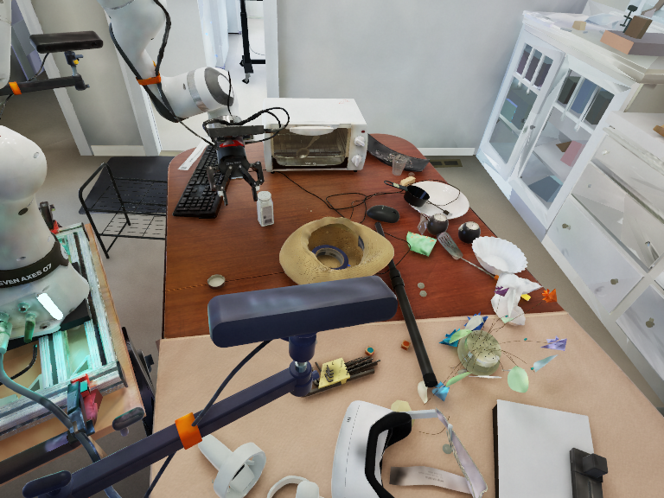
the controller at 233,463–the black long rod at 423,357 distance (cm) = 43.6
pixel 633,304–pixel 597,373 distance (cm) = 122.6
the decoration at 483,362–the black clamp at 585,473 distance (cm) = 24.7
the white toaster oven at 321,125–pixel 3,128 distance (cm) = 90.5
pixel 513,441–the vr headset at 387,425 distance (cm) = 25.9
